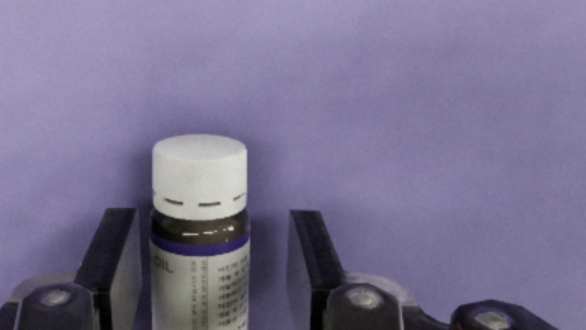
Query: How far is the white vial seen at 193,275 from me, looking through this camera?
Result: 12.9 cm
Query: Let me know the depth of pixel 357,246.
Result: 16.0 cm
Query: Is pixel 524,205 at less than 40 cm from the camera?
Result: yes
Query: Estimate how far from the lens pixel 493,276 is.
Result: 16.7 cm
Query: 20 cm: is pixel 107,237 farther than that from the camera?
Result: no
